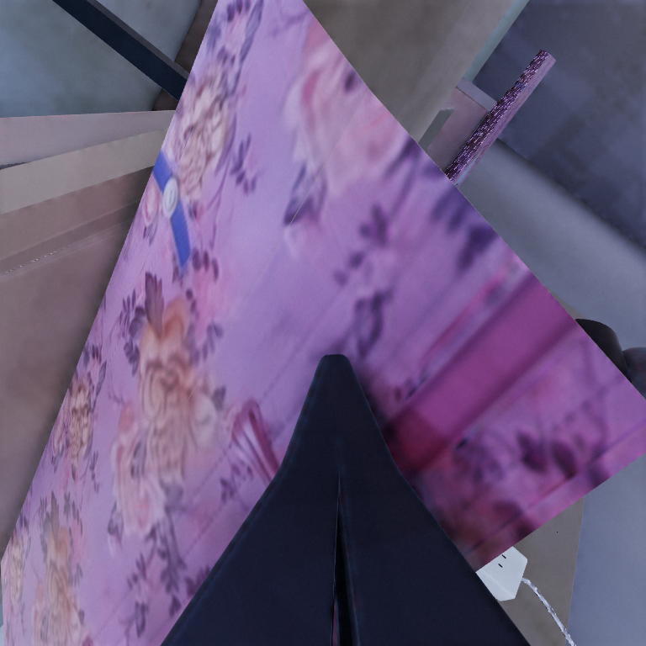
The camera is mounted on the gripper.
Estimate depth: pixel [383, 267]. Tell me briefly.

Approximately 11.3 centimeters.

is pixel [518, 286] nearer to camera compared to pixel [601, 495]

yes

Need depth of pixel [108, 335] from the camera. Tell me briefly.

Approximately 23.4 centimeters.

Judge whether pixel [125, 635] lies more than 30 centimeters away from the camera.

no

